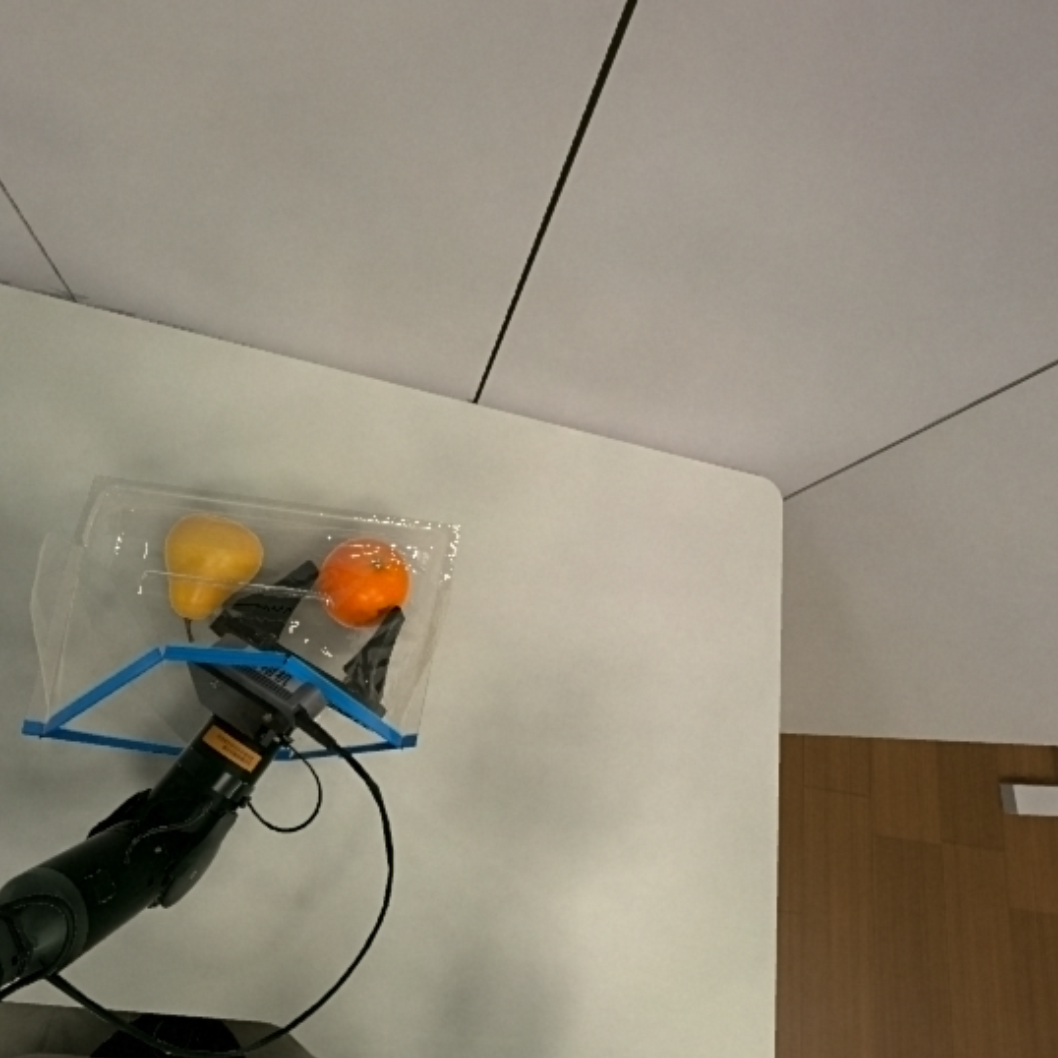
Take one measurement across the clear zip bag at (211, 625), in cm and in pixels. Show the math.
Actual span ≈ 26.3 cm
Edges: (31, 601), (432, 656)
Span in pixels = √((432 - 31)² + (656 - 601)²) = 405 px
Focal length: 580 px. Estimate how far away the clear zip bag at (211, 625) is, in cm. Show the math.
Depth = focal length × actual span / span in pixels = 580 × 26.3 / 405 = 37.7 cm
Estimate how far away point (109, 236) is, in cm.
47.6
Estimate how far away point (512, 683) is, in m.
0.551
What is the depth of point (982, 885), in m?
1.417
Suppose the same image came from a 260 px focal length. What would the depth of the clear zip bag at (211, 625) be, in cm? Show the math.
Depth = focal length × actual span / span in pixels = 260 × 26.3 / 405 = 16.9 cm
